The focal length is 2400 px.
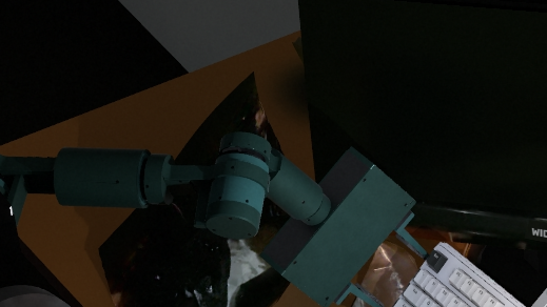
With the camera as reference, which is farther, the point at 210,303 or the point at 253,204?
the point at 210,303

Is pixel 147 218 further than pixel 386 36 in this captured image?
Yes

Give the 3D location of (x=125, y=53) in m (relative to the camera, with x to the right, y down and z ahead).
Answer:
(-0.275, -0.188, 4.480)

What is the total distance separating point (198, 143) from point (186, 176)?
0.473m

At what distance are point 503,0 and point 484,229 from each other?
313mm

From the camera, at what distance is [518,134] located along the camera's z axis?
260.0 centimetres

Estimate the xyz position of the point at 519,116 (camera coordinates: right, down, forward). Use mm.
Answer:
(264, -40, 2584)

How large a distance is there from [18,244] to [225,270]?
36.63 inches

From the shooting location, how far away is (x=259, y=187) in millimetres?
2368

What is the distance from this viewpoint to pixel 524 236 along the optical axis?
8.820 feet

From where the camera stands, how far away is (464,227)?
8.873 feet

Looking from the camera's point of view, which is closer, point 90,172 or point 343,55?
point 90,172

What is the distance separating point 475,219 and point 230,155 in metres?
0.423

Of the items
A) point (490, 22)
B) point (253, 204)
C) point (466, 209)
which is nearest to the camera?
point (253, 204)

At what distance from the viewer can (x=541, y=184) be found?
2.637 m

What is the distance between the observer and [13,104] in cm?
437.7

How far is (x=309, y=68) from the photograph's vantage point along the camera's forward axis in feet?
8.586

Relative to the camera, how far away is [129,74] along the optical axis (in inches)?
174.20

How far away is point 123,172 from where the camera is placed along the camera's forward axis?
238.9 centimetres

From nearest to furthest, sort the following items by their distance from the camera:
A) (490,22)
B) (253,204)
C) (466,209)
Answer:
(253,204) < (490,22) < (466,209)

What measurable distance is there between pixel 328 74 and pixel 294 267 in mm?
245

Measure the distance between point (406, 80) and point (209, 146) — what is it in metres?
0.340

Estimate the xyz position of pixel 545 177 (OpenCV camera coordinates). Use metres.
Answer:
(0.297, 0.026, 2.628)
